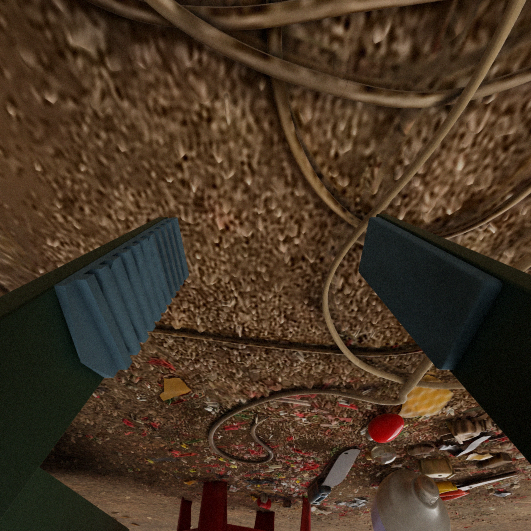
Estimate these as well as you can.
vertical offset of the brown cable @ (202, 28) from the tool axis in the tool frame (cm)?
=> up by 6.8
Are the gripper fingertips closer than 23 cm to the cable @ (494, 47)?
=> Yes.
Range to the spot at pixel (259, 311) (cm)? Just the number.
=> 16.5
Up or down in the image to point at the red candle bulb @ (388, 423)?
=> down
